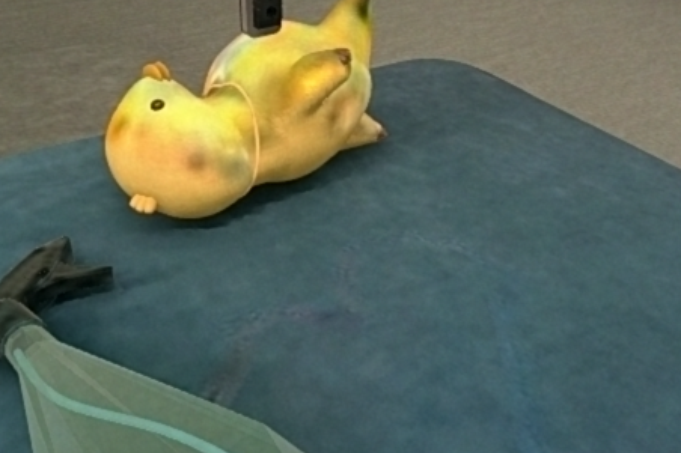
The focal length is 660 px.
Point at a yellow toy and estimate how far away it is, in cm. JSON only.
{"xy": [151, 140], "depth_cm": 38.7}
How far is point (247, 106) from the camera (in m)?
0.417
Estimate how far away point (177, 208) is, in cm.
40.7
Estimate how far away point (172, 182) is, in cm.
39.3
